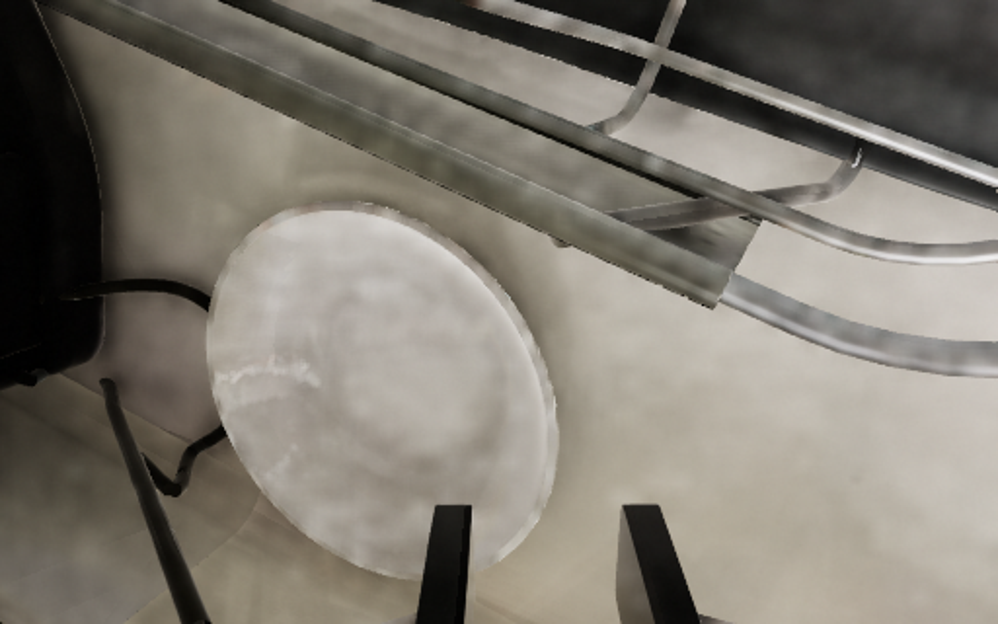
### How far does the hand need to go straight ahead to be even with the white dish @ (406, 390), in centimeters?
approx. 12.9 centimeters

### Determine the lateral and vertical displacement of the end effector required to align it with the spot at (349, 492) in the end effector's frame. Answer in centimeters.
left 6.7 centimeters, then down 7.5 centimeters

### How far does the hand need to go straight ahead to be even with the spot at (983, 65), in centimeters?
approx. 5.1 centimeters

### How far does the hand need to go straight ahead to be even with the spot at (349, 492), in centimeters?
approx. 12.4 centimeters

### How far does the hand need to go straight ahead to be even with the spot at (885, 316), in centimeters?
approx. 7.4 centimeters

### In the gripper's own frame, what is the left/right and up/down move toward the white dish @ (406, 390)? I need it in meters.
left 0.043 meters, then down 0.033 meters

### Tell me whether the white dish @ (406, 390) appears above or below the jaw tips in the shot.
above

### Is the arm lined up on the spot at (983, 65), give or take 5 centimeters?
nope

